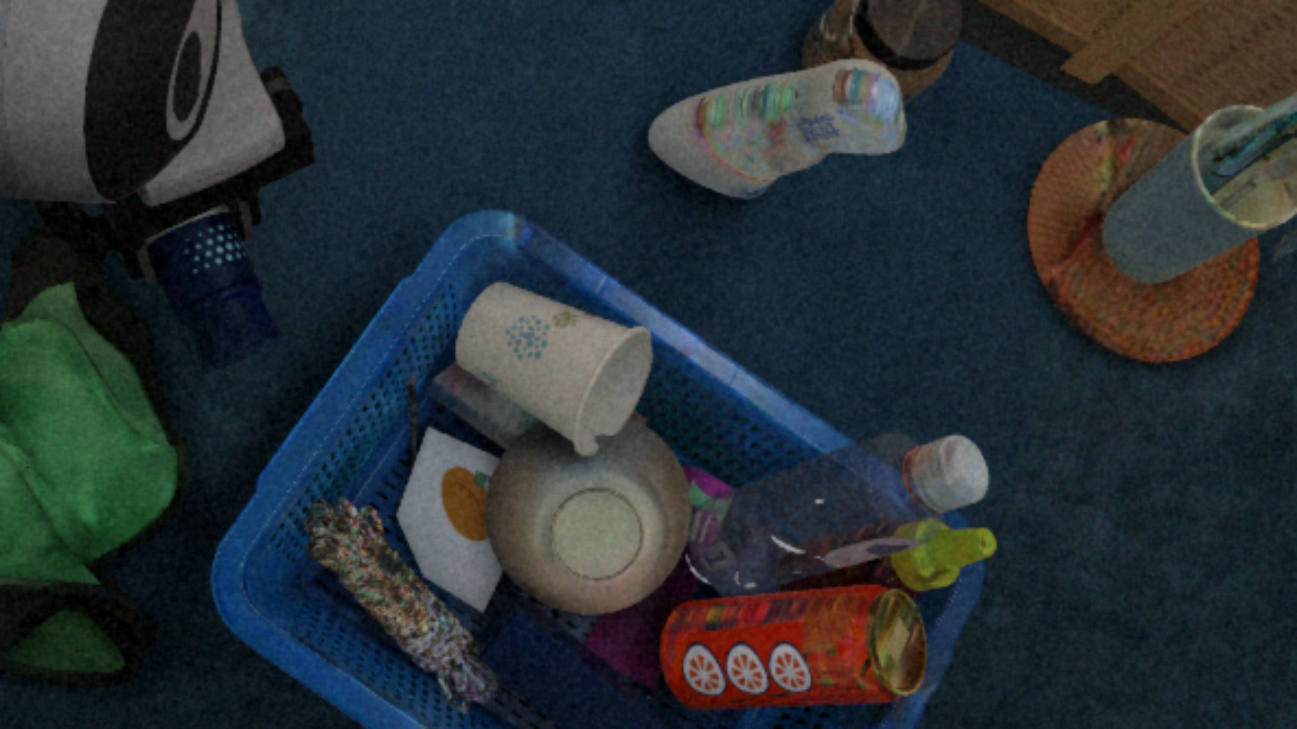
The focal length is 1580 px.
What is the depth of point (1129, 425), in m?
1.01
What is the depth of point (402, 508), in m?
0.91
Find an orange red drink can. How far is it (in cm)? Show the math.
Pixel: (798, 660)
Opposite edges: (659, 652), (926, 642)
Size in pixels = √((926 − 659)² + (652 − 642)²) = 267 px
Physical size ≈ 14.5 cm
Distance from the camera = focal length × physical size ÷ size in pixels = 1580 × 14.5 ÷ 267 = 85.8 cm
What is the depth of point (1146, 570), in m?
0.99
